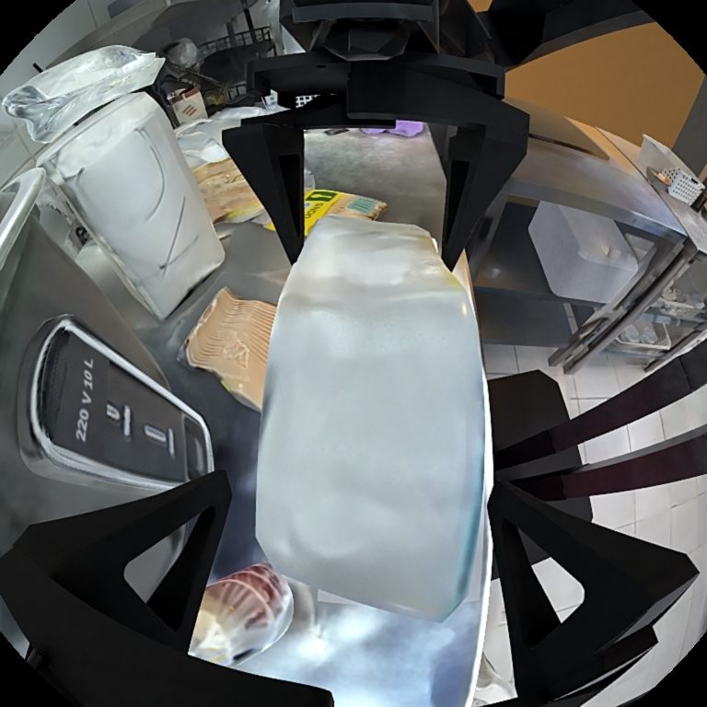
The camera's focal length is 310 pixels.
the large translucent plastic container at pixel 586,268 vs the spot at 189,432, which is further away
large translucent plastic container at pixel 586,268

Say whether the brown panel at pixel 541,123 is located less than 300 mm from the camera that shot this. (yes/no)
No.

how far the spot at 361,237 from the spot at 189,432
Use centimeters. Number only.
18.3

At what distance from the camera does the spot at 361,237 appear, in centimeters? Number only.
16.9

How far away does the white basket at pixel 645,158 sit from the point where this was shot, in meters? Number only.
0.545

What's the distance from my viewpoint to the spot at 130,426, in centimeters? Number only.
13.5

